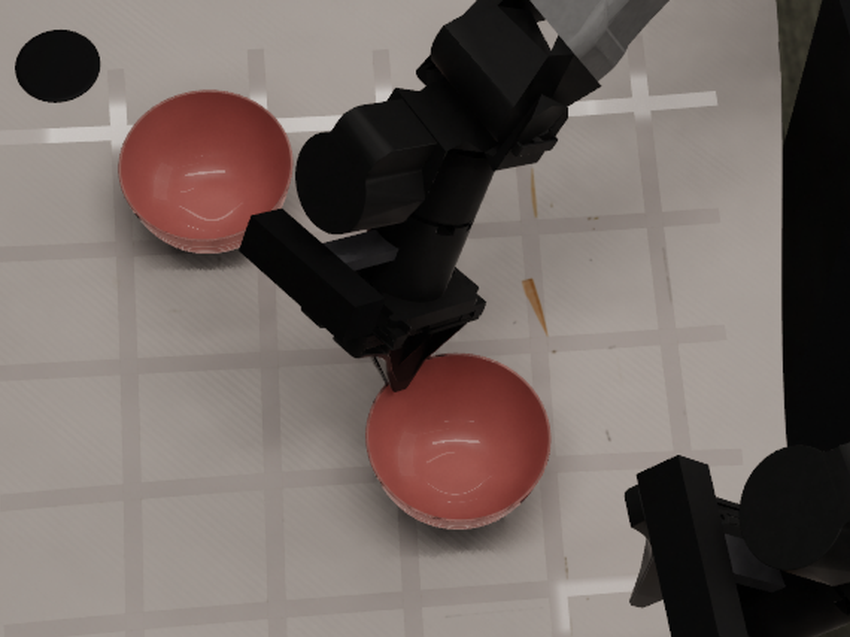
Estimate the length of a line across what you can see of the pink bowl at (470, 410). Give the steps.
Physical size ≈ 11.4 cm
Edges: (382, 487), (536, 394)
Apparent size = √((536 - 382)² + (487 - 394)²) = 180 px
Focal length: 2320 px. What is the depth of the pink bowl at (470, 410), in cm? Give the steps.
Depth = focal length × physical size / apparent size = 2320 × 11.4 / 180 = 146.9 cm
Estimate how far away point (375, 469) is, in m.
1.443
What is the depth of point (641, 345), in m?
1.564
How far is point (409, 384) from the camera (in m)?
1.478
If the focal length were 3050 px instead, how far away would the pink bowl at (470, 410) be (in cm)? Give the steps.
Depth = focal length × physical size / apparent size = 3050 × 11.4 / 180 = 193.2 cm
